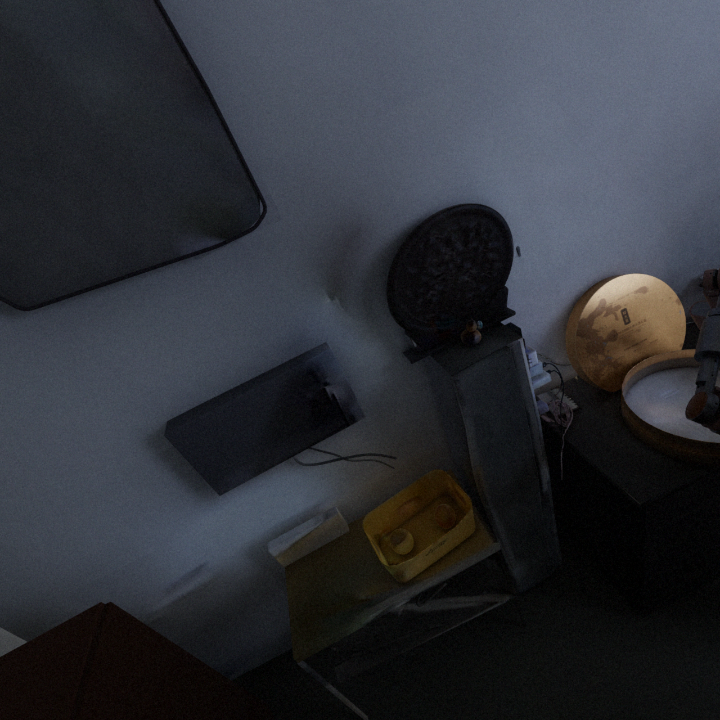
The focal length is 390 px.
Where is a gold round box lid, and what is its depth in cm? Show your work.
Position in the image: (602, 334)
Edges: (569, 360), (675, 293)
Size in pixels = √((675 − 569)² + (360 − 293)²) = 125 px
Actual size ≈ 35.8 cm
Depth = focal length × actual size ÷ size in pixels = 390 × 35.8 ÷ 125 = 111.7 cm
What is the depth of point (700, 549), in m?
1.102
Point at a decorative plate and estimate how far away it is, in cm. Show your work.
Position in the image: (446, 268)
Edges: (388, 305), (513, 245)
Size in pixels = √((513 − 388)² + (305 − 245)²) = 139 px
Actual size ≈ 34.5 cm
Depth = focal length × actual size ÷ size in pixels = 390 × 34.5 ÷ 139 = 96.8 cm
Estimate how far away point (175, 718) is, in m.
0.970
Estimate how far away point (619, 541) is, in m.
1.133
